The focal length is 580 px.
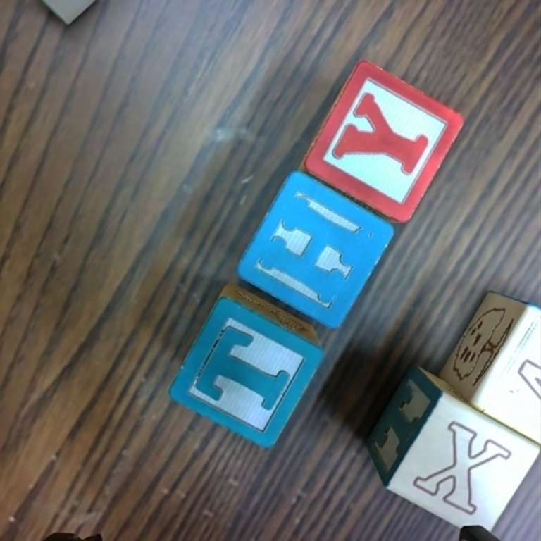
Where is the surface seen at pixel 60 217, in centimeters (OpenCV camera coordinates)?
(-6.2, -1.6, 17.3)

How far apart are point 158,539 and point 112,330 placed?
0.07m

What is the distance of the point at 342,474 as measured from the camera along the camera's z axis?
0.18 meters

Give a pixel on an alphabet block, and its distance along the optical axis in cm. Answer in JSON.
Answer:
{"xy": [364, 157], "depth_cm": 14.3}

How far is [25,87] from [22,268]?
53 millimetres

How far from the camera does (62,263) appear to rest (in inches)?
6.86

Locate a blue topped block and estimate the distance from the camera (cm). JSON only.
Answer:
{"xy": [299, 251], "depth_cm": 14.5}

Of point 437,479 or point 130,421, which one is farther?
point 130,421

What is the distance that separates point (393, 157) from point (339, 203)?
0.67 inches

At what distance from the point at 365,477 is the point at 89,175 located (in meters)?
0.12

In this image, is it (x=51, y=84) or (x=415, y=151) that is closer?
(x=415, y=151)

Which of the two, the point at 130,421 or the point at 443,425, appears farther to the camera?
the point at 130,421

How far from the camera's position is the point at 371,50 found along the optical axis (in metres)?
0.17

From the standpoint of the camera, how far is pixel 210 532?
0.599 ft

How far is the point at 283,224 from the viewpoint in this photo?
0.470 feet

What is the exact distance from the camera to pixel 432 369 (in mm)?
179

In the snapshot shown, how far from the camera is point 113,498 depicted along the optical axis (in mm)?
181

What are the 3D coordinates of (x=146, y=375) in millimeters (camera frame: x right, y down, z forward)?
(-38, 32, 178)

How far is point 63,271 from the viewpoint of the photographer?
0.17 meters
